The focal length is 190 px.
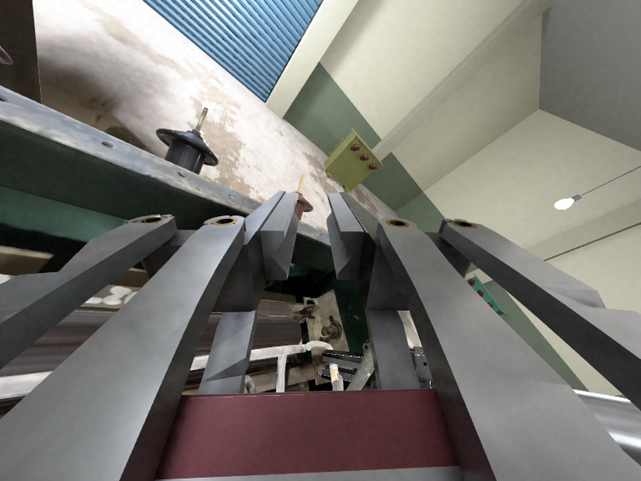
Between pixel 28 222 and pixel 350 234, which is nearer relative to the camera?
pixel 350 234

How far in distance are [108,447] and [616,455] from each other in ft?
0.108

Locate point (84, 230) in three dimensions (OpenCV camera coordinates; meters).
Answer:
(-0.466, -0.019, 0.369)

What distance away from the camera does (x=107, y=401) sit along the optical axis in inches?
0.54

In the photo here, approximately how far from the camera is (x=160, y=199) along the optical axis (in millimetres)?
249

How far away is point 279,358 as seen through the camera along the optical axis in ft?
1.051

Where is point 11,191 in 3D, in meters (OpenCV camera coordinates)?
(-0.525, -0.083, 0.317)

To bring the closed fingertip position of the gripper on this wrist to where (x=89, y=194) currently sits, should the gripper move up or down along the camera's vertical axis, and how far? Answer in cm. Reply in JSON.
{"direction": "up", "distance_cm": 3.6}

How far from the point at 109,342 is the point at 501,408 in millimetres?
34

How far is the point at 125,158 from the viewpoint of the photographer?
21.2 centimetres

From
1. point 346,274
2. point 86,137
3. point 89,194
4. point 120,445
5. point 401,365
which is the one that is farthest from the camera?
point 89,194

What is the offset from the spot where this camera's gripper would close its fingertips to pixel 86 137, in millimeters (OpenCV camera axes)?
(-241, -89, 79)

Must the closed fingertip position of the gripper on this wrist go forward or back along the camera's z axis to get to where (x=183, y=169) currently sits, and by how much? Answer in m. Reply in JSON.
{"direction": "forward", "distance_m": 0.143}

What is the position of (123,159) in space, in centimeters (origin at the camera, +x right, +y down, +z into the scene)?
(-22.1, -9.1, 21.0)

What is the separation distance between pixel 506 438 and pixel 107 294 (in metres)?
0.393

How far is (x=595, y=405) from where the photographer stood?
0.596ft

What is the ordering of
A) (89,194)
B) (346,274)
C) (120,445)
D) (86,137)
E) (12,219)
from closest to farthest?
(120,445), (346,274), (86,137), (89,194), (12,219)

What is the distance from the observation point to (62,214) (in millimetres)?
351

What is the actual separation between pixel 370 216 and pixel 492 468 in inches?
2.58

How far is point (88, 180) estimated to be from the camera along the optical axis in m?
0.213

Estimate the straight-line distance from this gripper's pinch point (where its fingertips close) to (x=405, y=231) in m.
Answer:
0.079

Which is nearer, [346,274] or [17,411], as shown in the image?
[17,411]

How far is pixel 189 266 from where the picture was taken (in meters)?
0.029

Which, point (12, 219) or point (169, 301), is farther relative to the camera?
point (12, 219)

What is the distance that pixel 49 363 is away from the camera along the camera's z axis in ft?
0.592

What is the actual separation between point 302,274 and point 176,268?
0.579 meters

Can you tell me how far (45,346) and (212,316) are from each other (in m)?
0.154
